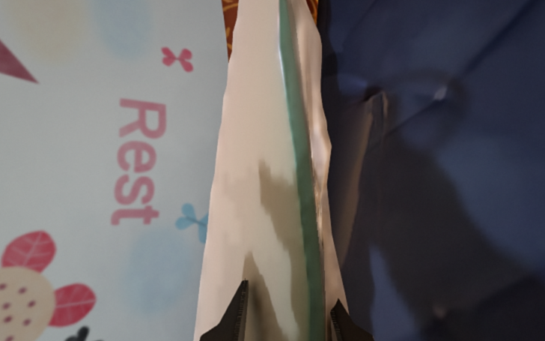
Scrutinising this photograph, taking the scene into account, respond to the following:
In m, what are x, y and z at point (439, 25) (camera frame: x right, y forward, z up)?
(0.241, 0.382, 0.208)

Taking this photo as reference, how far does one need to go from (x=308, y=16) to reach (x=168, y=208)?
29.0 centimetres

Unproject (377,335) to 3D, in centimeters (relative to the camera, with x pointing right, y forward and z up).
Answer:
(14.0, 35.4, -22.0)

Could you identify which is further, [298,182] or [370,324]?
[370,324]

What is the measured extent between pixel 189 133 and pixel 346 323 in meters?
0.34

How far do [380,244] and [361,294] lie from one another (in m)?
0.07

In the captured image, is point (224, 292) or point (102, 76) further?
point (102, 76)

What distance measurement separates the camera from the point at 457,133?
32.6 centimetres

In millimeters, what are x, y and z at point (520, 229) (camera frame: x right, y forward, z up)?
(244, 260, -58)

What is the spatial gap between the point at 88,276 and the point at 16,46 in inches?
10.64

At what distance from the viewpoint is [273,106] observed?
0.13 meters

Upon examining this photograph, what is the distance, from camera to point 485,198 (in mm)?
286

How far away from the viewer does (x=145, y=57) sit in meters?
0.37

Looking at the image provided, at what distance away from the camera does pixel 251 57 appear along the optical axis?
18.0 cm

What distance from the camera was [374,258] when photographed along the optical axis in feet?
1.20

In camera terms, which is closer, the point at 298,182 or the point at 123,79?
the point at 298,182

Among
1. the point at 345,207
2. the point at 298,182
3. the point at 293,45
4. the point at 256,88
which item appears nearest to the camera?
the point at 298,182

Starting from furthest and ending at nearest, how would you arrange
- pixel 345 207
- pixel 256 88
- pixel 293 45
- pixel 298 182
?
pixel 345 207
pixel 256 88
pixel 293 45
pixel 298 182

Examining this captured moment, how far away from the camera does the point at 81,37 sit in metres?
0.33

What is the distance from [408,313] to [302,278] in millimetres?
333

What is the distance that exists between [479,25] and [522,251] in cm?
28.0

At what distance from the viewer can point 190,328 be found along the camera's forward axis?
13.90 inches

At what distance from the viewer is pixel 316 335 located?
8.5 cm
